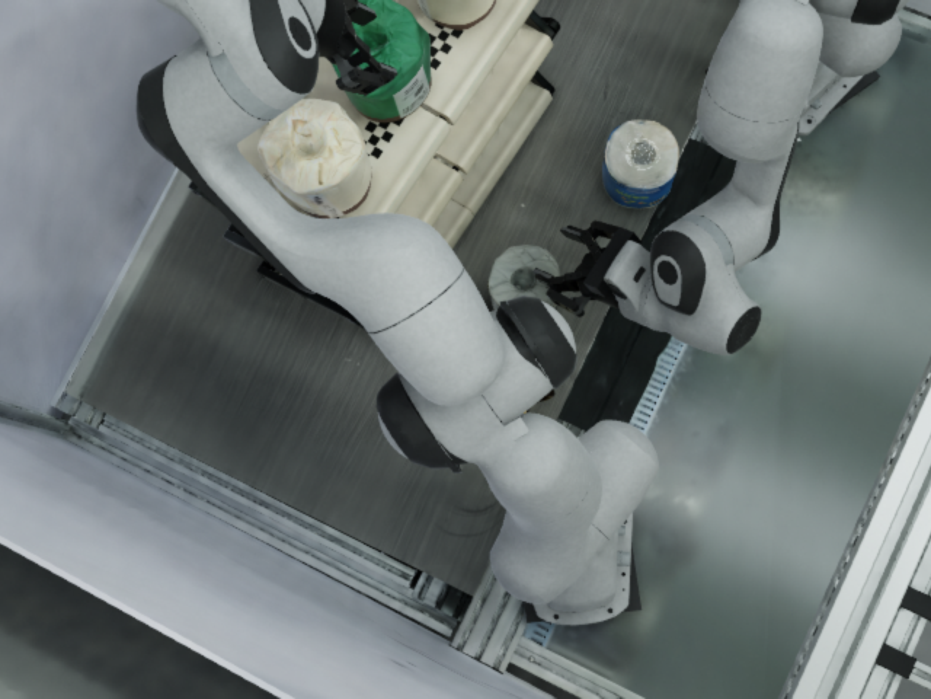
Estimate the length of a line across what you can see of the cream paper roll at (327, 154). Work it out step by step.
Physical span ≈ 11.7 cm
Opposite edges: (279, 189), (360, 132)
Span in pixels = √((360 − 279)² + (189 − 132)²) = 99 px
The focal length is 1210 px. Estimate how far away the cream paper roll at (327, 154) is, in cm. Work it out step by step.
Distance = focal length × physical span / span in pixels = 1210 × 11.7 / 99 = 143.0 cm
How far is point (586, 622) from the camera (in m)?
1.78
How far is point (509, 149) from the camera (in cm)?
191.4
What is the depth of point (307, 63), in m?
1.06
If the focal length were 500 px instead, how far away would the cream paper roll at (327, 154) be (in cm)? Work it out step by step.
Distance = focal length × physical span / span in pixels = 500 × 11.7 / 99 = 59.1 cm
